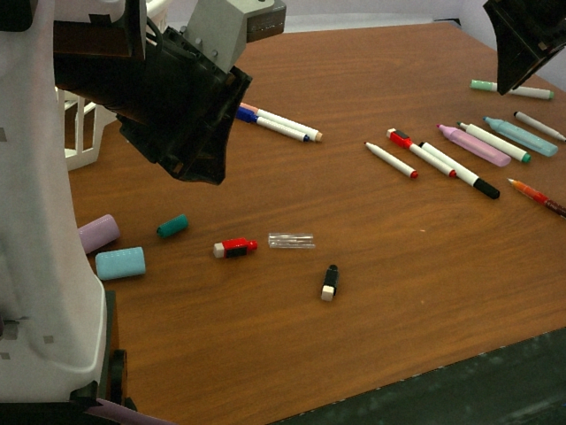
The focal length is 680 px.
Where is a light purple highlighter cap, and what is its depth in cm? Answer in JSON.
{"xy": [103, 226], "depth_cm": 61.7}
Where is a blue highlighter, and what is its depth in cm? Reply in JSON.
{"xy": [526, 140], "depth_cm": 87.3}
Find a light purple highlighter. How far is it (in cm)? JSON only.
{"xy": [481, 146], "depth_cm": 83.9}
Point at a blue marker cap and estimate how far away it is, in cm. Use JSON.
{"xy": [242, 113], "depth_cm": 85.0}
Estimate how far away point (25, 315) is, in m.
0.243
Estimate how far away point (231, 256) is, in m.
0.628
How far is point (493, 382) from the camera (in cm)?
53.5
